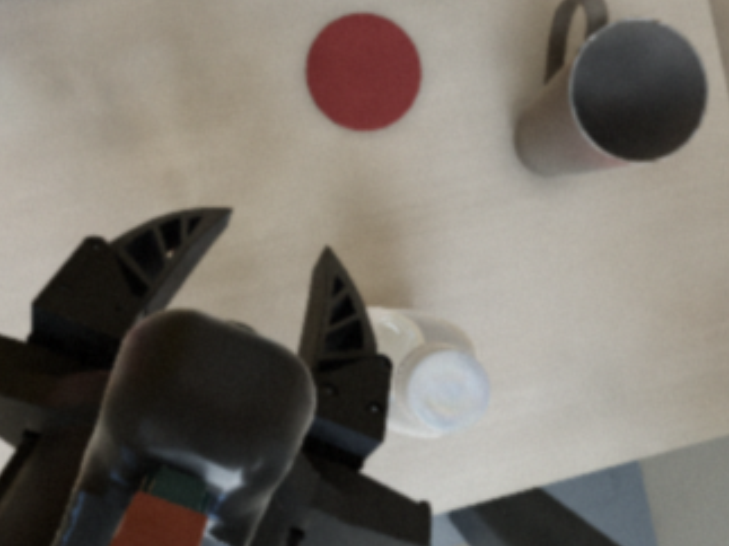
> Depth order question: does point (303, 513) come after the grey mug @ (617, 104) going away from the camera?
No.
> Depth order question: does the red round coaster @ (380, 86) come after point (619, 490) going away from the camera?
No.
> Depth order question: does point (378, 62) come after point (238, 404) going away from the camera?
Yes.
